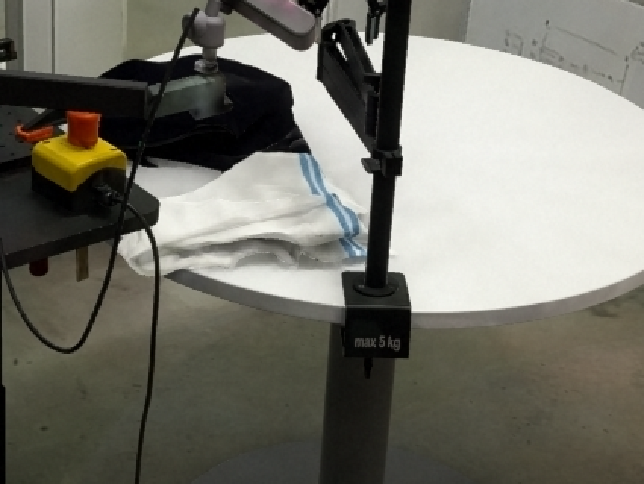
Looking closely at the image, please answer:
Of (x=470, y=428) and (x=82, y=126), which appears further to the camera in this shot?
(x=470, y=428)

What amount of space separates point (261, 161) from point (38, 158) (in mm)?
436

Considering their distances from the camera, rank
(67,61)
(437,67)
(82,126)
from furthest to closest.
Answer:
(67,61) > (437,67) > (82,126)

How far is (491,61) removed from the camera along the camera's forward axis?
105.93 inches

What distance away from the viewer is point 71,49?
131.23 inches

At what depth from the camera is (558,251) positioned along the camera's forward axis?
213.6 centimetres

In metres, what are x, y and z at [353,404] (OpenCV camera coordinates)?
(0.047, 0.241, 2.518)

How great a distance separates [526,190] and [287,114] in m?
0.354

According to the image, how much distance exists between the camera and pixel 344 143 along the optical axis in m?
2.382

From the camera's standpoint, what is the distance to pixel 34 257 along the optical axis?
1.794 metres

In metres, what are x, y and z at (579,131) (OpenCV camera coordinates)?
(0.377, -0.162, 2.469)

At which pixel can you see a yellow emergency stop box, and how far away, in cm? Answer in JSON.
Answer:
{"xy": [79, 176], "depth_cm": 183.5}

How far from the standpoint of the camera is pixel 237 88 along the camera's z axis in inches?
90.85

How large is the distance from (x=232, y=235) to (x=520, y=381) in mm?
1269

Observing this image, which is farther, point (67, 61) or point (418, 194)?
point (67, 61)

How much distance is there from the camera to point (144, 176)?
7.384 feet

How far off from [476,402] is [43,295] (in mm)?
890

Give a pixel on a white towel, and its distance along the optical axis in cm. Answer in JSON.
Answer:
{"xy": [328, 226], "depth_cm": 205.5}

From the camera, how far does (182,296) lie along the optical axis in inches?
133.06
